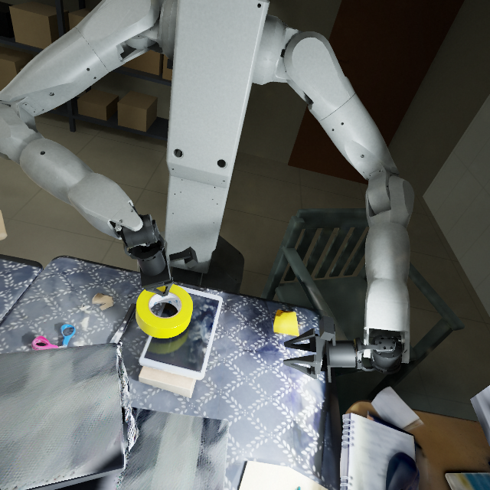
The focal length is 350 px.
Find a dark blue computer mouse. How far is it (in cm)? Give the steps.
Position in the image: (409, 475)
Edges: (386, 470), (418, 470)
Apparent span = 418 - 386 = 32 px
Physical span ≈ 6.0 cm
Distance = focal length * physical span / apparent span = 350 * 6.0 / 32 = 65.6 cm
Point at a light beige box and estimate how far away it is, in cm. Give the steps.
Position in the image: (157, 380)
Edges: (139, 375), (193, 388)
Apparent span = sqrt((193 - 139)^2 + (388 - 375)^2) = 56 px
Physical span ≈ 12.8 cm
Distance = focal length * physical span / apparent span = 350 * 12.8 / 56 = 80.0 cm
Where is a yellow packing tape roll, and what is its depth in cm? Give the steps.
Position in the image: (142, 311)
Edges: (135, 317), (192, 307)
Apparent span = sqrt((192 - 135)^2 + (317 - 307)^2) = 58 px
Physical span ≈ 13.9 cm
Distance = focal length * physical span / apparent span = 350 * 13.9 / 58 = 83.9 cm
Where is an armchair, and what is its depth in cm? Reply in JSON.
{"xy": [347, 291], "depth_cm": 160.2}
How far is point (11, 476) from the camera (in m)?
0.35
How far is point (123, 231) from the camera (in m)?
0.71
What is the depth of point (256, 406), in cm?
83.0
